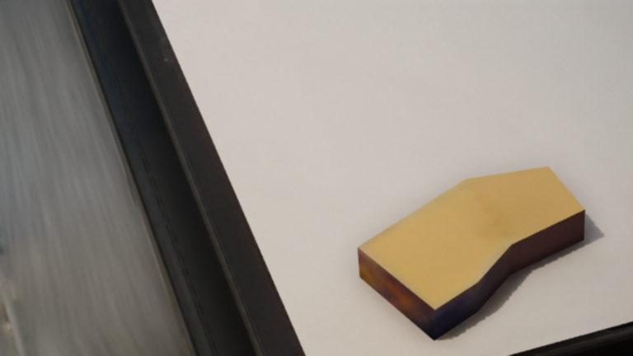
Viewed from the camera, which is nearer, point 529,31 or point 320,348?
point 320,348

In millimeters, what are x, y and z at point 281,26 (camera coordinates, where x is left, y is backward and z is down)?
(11, -767, -48)

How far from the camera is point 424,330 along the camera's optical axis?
26.41 inches

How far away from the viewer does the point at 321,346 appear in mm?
669

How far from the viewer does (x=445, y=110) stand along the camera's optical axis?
73.5cm

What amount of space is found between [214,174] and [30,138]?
0.302 ft

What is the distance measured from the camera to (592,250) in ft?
2.266

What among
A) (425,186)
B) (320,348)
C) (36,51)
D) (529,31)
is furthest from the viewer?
(36,51)

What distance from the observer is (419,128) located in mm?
730

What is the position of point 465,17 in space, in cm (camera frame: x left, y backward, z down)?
(-4.7, -76.6, -5.1)

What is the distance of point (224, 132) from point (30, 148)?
0.277 feet

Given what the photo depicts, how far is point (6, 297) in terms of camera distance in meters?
0.740

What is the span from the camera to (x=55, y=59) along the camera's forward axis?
81.8 cm

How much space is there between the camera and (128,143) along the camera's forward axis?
75.5cm

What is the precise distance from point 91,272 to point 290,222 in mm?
76

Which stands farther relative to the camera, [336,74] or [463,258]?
[336,74]
